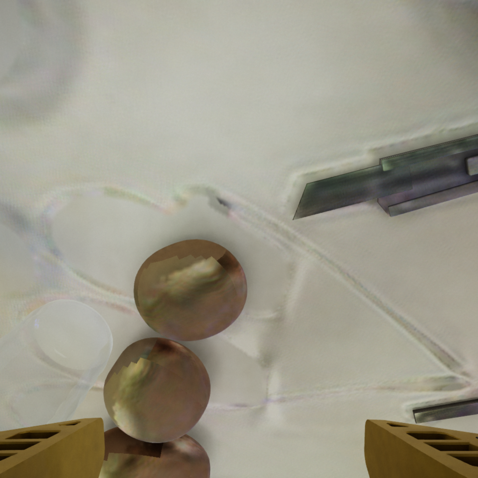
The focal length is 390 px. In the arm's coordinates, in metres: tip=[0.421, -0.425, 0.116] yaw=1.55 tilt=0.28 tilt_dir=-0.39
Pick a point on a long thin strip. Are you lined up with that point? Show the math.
Long thin strip: at (438, 415)
Going straight down, the gripper lands at: (255, 290)
Error right in the image: about 0.115 m
Error up in the image: about -0.077 m
Image right, in the arm's axes = (cos(yaw), sin(yaw)) = (cos(1.55), sin(1.55)) = (0.021, 1.000)
Image up, in the arm's axes = (-sin(yaw), cos(yaw)) = (-1.000, 0.021)
Move = error right * image right + error up * image up = 0.115 * (0.021, 1.000) + (-0.077) * (-1.000, 0.021) = (0.079, 0.113) m
Goal = tip + move = (0.421, -0.425) + (0.079, 0.113) = (0.500, -0.312) m
Length of the move = sqrt(0.079^2 + 0.113^2) = 0.138 m
Lined up (within 0.02 m)? 0.138 >= 0.02, so no
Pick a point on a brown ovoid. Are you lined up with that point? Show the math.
Brown ovoid: at (186, 305)
Going straight down, the gripper lands at: (255, 290)
Error right in the image: about -0.030 m
Error up in the image: about 0.012 m, after correcting for the viewing angle (in raw pixels, the point is below the landing spot)
Image right, in the arm's axes = (cos(yaw), sin(yaw)) = (cos(1.55), sin(1.55)) = (0.021, 1.000)
Image up, in the arm's axes = (-sin(yaw), cos(yaw)) = (-1.000, 0.021)
Move = error right * image right + error up * image up = -0.030 * (0.021, 1.000) + 0.012 * (-1.000, 0.021) = (-0.013, -0.030) m
Goal = tip + move = (0.421, -0.425) + (-0.013, -0.030) = (0.408, -0.455) m
Length of the move = sqrt((-0.013)^2 + (-0.030)^2) = 0.033 m
Lined up (within 0.02 m)? 0.033 >= 0.02, so no
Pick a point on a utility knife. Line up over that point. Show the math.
Utility knife: at (415, 169)
Going straight down, the gripper lands at: (255, 290)
Error right in the image: about 0.078 m
Error up in the image: about 0.074 m
Image right, in the arm's axes = (cos(yaw), sin(yaw)) = (cos(1.55), sin(1.55)) = (0.021, 1.000)
Image up, in the arm's axes = (-sin(yaw), cos(yaw)) = (-1.000, 0.021)
Move = error right * image right + error up * image up = 0.078 * (0.021, 1.000) + 0.074 * (-1.000, 0.021) = (-0.072, 0.080) m
Goal = tip + move = (0.421, -0.425) + (-0.072, 0.080) = (0.349, -0.345) m
Length of the move = sqrt((-0.072)^2 + 0.080^2) = 0.108 m
Lined up to begin with (within 0.02 m)? 0.108 >= 0.02, so no
